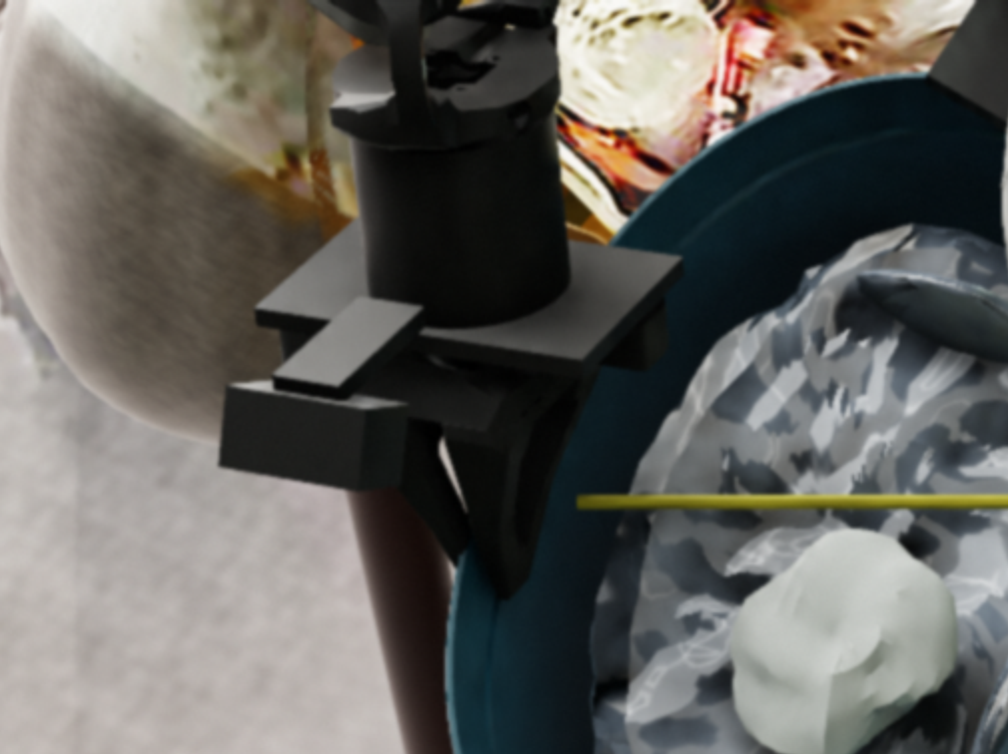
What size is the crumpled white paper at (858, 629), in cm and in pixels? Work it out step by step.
Physical size ≈ 6.9 cm
Opposite edges: (740, 719), (934, 572)
Size in pixels = √((934 − 740)² + (719 − 572)²) = 243 px
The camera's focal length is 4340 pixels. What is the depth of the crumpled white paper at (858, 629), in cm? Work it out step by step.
Distance = focal length × physical size / size in pixels = 4340 × 6.9 / 243 = 123.2 cm
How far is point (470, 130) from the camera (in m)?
1.165
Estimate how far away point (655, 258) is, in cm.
123.0
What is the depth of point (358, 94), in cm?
116.8
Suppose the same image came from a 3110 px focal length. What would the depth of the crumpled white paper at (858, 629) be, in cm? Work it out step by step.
Distance = focal length × physical size / size in pixels = 3110 × 6.9 / 243 = 88.3 cm
